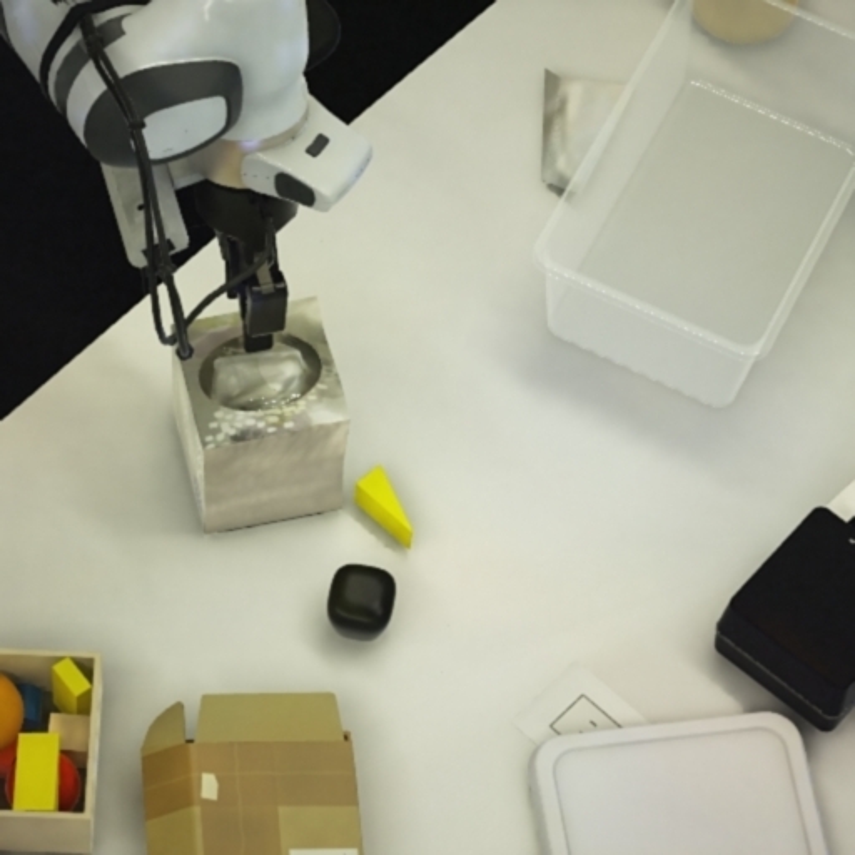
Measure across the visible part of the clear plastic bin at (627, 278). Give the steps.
True span ≈ 33.2 cm
Edge pixels: (617, 363), (803, 9)
Apparent span = √((803 − 617)² + (363 − 9)²) = 400 px
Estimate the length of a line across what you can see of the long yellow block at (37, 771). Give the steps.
True span ≈ 3.1 cm
Edge pixels: (15, 771), (58, 772)
Apparent span = √((58 − 15)² + (772 − 771)²) = 43 px
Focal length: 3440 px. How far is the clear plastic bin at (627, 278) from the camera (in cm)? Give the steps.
Depth = focal length × true span / apparent span = 3440 × 33.2 / 400 = 285.5 cm
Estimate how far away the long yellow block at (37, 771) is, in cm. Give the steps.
Depth = focal length × true span / apparent span = 3440 × 3.1 / 43 = 248.0 cm
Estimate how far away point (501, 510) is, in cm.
265.1
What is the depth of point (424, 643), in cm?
258.7
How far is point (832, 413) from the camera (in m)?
2.716
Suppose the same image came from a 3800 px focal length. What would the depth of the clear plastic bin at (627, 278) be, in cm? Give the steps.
Depth = focal length × true span / apparent span = 3800 × 33.2 / 400 = 315.4 cm
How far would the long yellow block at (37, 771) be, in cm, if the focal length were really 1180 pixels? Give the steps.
Depth = focal length × true span / apparent span = 1180 × 3.1 / 43 = 85.1 cm
